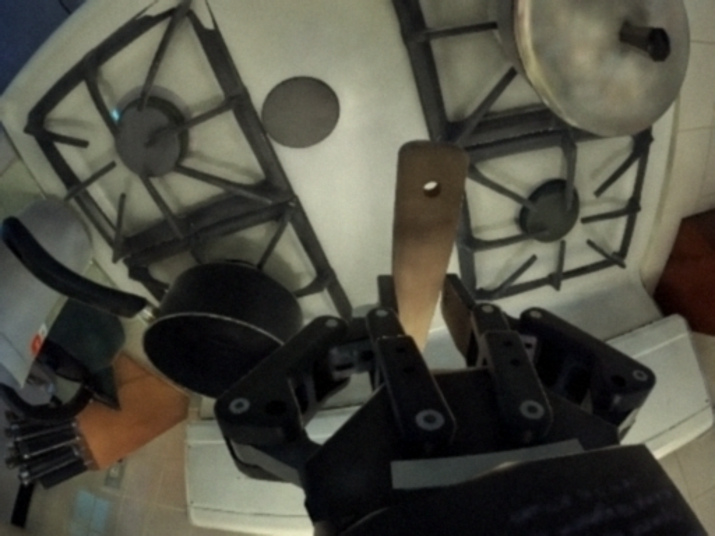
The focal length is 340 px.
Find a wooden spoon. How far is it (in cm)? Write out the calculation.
Position in the image: (421, 268)
Opposite edges: (392, 241), (452, 249)
Size in pixels = √((452 - 392)² + (249 - 241)²) = 61 px
Real size ≈ 2.7 cm
Distance from the camera = focal length × real size / size in pixels = 340 × 2.7 / 61 = 15.0 cm
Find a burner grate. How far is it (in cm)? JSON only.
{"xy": [35, 124], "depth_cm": 23.1}
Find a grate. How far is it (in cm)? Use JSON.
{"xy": [469, 277], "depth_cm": 41.3}
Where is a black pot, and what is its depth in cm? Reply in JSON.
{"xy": [189, 344], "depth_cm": 41.7}
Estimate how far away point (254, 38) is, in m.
0.228
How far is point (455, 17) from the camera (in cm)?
23.0
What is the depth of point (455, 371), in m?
0.096
